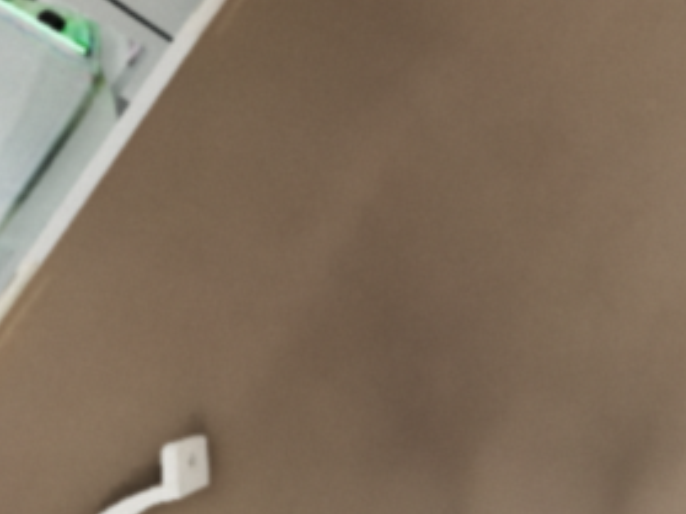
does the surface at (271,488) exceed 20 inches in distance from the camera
no
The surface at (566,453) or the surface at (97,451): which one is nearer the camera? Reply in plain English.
Looking at the surface at (566,453) and the surface at (97,451), the camera sits closer to the surface at (566,453).
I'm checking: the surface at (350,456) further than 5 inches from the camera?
yes
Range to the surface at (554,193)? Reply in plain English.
The z-distance from the camera to the surface at (554,193) is 8.9 inches.
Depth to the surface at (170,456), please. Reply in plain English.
The depth of the surface at (170,456) is 9.6 inches.
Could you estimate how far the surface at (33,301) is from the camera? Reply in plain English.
The surface at (33,301) sits 11.7 inches from the camera.
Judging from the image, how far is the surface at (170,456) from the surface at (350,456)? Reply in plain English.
Straight-line distance, the surface at (170,456) to the surface at (350,456): 2.6 inches.
